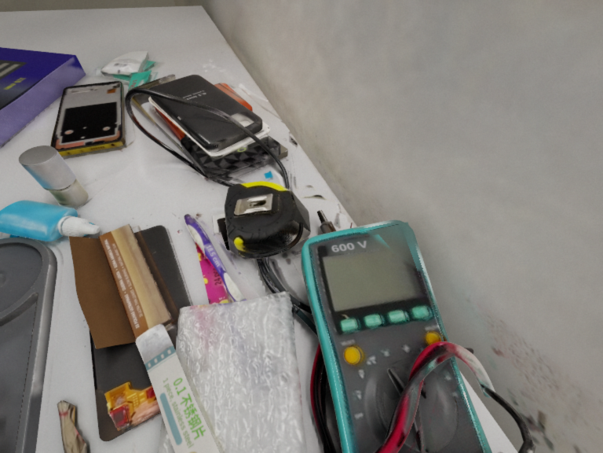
estimated 3D distance, the blue dropper bottle @ (25, 222) to the teal multimeter @ (402, 404): 32.6 centimetres.
proximity winner the brown packet @ (118, 267) vs the teal multimeter @ (402, 404): The teal multimeter.
distance from camera to the bubble wrap bag @ (257, 370): 17.7 centimetres.
distance from the bubble wrap bag @ (257, 370) to the brown packet @ (118, 267): 15.0 centimetres.
farther from camera (the capped bottle @ (74, 194) vs pixel (466, 401)): The capped bottle @ (74, 194).
